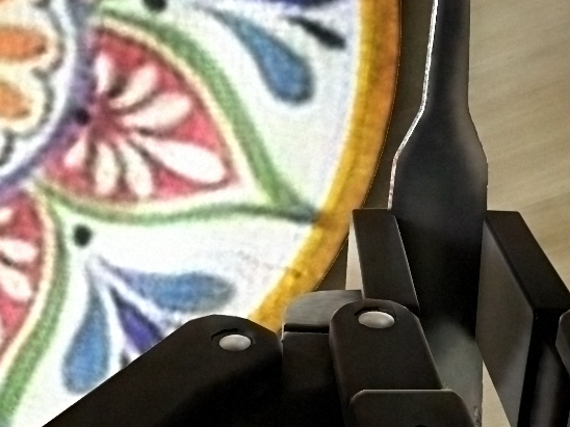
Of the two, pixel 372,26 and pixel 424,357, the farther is pixel 372,26.
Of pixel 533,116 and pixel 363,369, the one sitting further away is pixel 533,116.
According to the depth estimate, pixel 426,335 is one hundred sixty-seven millimetres from the camera.
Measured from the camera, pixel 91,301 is two hundred eighty-three millimetres away.
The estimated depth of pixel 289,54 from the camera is two hundred fifty-one millimetres.
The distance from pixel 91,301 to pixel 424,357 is one hundred eighty-three millimetres.
